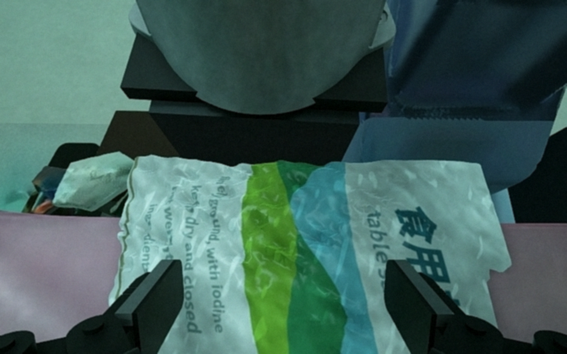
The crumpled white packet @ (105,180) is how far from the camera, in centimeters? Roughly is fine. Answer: The crumpled white packet @ (105,180) sits 55 cm from the camera.
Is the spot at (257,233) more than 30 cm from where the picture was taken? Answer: No.
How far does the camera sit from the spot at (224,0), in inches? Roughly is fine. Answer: The distance between the lens and the spot at (224,0) is 5 in.
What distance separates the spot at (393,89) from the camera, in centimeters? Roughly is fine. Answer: From the lens, the spot at (393,89) is about 35 cm away.
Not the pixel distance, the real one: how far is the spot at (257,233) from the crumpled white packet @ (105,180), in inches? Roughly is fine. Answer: The spot at (257,233) and the crumpled white packet @ (105,180) are 21 in apart.
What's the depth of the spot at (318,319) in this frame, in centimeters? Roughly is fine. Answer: The spot at (318,319) has a depth from the camera of 14 cm.
